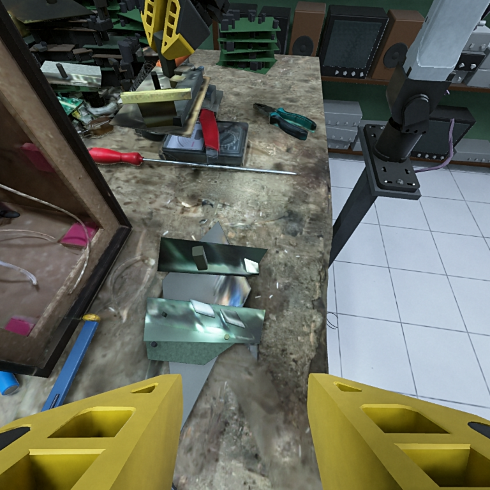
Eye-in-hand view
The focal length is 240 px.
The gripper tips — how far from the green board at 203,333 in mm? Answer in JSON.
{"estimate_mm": 228}
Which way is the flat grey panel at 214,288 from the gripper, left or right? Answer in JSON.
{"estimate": "left"}
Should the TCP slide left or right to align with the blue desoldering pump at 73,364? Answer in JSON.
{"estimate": "left"}
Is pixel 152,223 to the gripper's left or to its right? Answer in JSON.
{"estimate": "left"}
